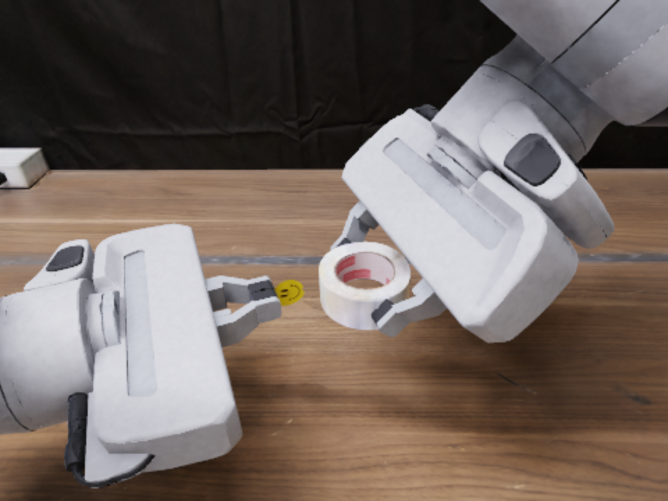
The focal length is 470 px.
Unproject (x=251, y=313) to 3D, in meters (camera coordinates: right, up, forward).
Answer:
(-0.057, -0.043, 0.319)

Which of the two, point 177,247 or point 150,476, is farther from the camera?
point 150,476

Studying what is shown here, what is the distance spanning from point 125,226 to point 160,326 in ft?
1.530

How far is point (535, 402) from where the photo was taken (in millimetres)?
453

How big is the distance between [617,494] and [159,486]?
374 mm

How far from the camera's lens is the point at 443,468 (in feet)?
1.316

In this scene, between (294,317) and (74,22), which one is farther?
(74,22)

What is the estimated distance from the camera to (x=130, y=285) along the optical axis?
1.083 feet

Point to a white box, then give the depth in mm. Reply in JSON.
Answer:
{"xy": [22, 164], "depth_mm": 778}

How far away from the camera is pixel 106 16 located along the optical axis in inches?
27.34

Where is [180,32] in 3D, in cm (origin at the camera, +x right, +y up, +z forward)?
(-23.8, 33.6, 71.6)

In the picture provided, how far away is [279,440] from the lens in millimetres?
421

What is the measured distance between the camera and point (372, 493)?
38.4 cm

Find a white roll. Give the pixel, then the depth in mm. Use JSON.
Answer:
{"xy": [358, 316], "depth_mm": 322}

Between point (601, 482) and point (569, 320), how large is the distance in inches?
7.47

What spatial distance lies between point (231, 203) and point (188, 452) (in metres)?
0.543

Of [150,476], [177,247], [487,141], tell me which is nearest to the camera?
[487,141]

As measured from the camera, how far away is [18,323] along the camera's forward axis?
0.264m

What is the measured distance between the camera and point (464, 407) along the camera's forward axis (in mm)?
449
